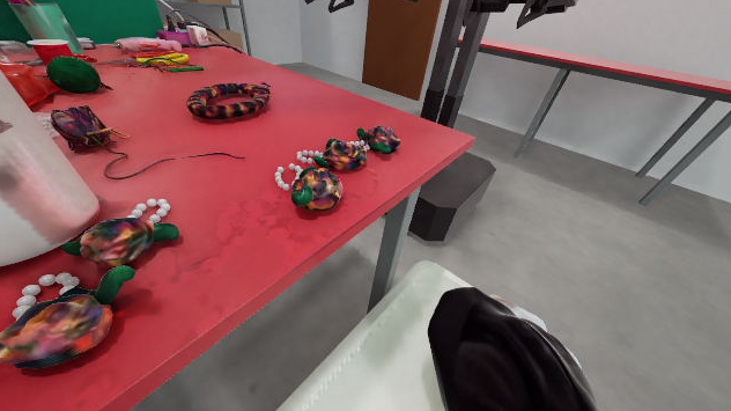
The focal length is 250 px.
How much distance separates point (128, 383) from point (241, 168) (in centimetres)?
20.8

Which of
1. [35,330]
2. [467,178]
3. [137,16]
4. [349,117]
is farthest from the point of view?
[467,178]

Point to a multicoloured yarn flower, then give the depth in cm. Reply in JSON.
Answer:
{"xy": [76, 314], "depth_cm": 13.0}

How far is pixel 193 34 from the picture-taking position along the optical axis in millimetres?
718

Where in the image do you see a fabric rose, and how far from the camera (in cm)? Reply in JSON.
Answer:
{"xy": [324, 189], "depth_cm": 23.2}

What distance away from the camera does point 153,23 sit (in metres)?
0.716

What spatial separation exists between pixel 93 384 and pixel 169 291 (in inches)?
2.09

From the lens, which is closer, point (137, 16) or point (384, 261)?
point (384, 261)

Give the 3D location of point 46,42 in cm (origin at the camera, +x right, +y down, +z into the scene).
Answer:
(-56.6, -29.1, 44.7)

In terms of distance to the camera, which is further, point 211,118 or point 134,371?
point 211,118

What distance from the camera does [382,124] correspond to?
43.2 cm

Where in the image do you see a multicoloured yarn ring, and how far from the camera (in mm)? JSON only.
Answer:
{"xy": [215, 112], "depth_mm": 358}

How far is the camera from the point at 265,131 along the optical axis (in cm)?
36.6

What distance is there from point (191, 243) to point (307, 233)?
0.294 feet

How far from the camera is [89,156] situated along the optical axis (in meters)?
0.275

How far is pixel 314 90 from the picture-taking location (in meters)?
0.540

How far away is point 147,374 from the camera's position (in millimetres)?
133

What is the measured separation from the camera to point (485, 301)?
1.487 feet

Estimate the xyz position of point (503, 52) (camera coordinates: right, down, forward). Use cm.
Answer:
(101.0, -111.7, 181.7)

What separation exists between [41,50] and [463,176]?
1.335m
